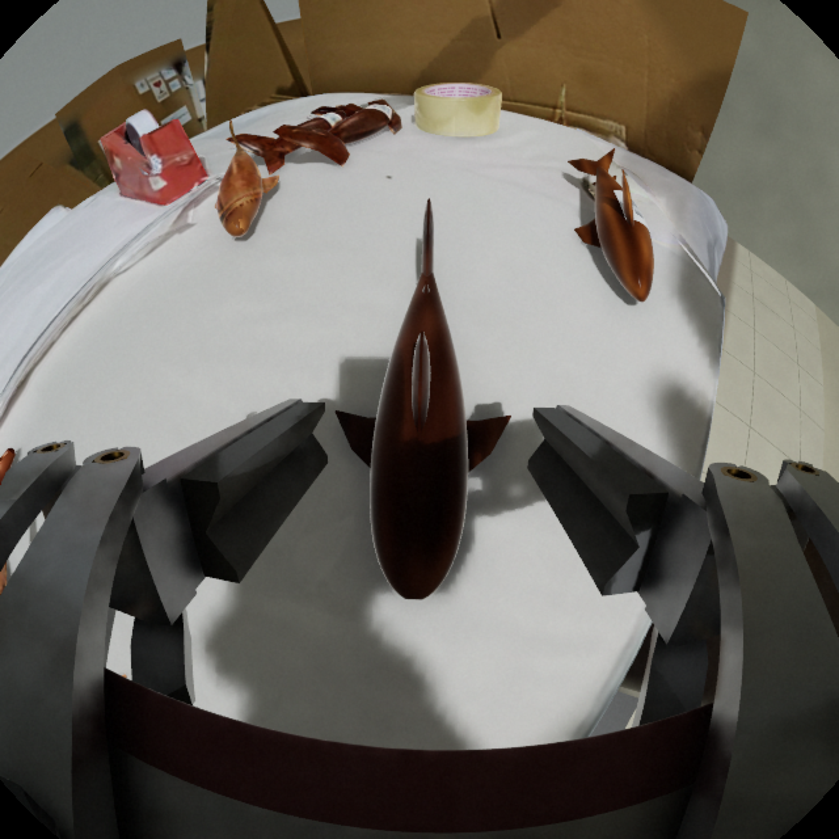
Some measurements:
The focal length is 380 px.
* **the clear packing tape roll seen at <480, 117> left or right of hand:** right
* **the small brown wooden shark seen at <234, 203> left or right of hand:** left
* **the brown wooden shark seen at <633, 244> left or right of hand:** right
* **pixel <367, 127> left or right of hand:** left
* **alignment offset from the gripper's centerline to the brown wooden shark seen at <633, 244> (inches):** right 5 / up 4
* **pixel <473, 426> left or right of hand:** right
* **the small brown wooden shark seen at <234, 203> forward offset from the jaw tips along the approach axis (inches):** 6
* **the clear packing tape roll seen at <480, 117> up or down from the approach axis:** up
